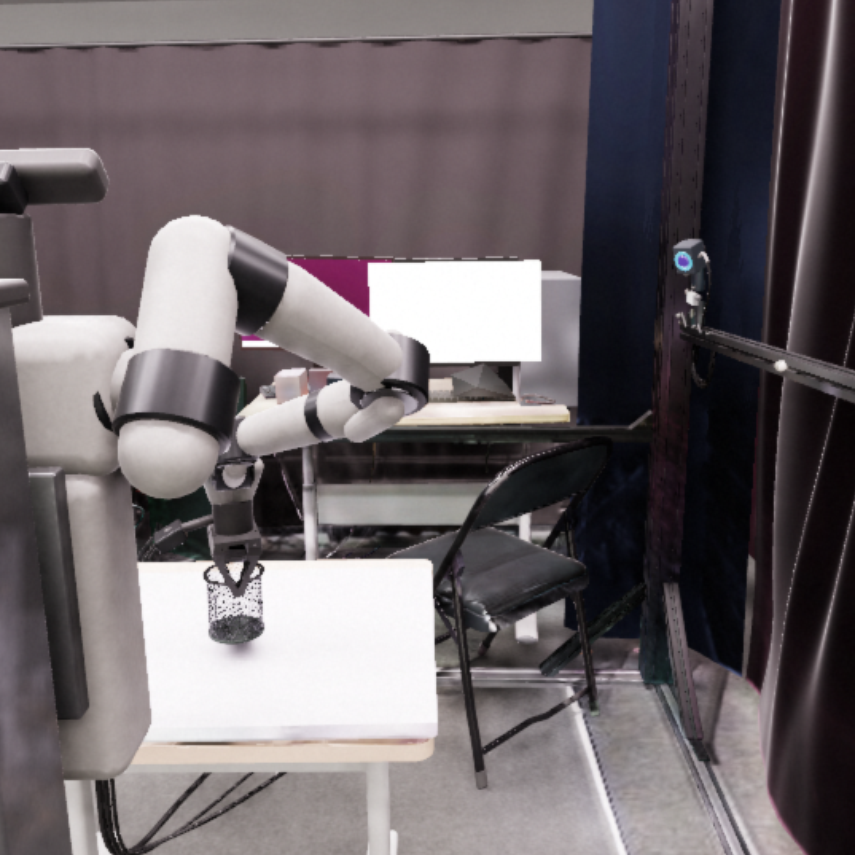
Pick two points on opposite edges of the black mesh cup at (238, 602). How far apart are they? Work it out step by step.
Real size ≈ 8.0 cm
Endpoints: (207, 604), (262, 602)
Size in the image = √((262 − 207)² + (604 − 602)²) = 55 px
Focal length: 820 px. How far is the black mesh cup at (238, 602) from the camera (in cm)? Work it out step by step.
Depth = focal length × real size ÷ size in the image = 820 × 8.0 ÷ 55 = 119.3 cm
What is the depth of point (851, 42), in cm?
152.5
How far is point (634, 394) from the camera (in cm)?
227.2
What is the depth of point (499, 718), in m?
2.13
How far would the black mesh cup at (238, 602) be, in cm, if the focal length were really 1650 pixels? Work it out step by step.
Depth = focal length × real size ÷ size in the image = 1650 × 8.0 ÷ 55 = 240.0 cm
